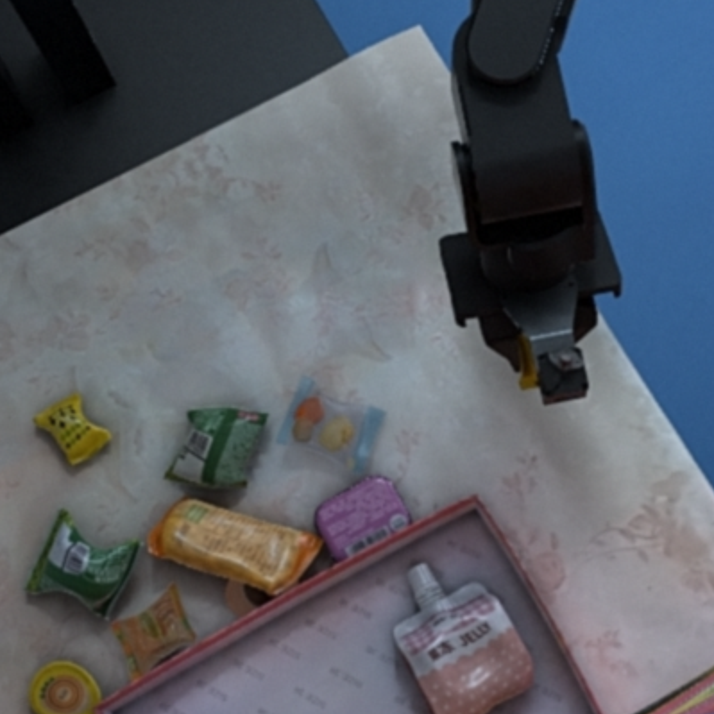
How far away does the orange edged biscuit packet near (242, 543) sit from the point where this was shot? 0.916 m.
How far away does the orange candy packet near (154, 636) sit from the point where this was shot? 0.903 m.
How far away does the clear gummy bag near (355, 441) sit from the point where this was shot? 0.943 m.
